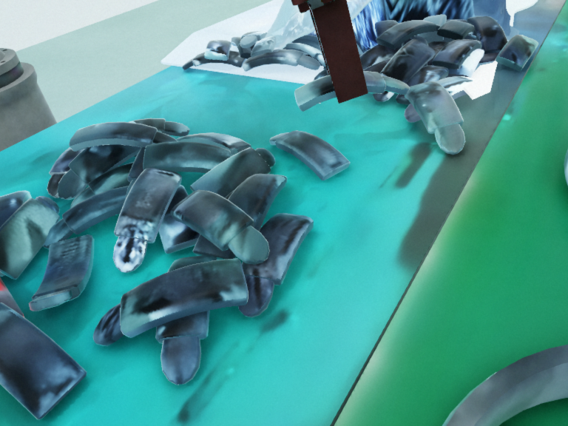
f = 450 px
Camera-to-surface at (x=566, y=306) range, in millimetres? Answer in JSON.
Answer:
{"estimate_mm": 209}
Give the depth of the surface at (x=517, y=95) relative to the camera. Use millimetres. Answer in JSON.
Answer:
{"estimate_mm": 386}
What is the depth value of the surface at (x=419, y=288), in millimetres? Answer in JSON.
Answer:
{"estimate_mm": 227}
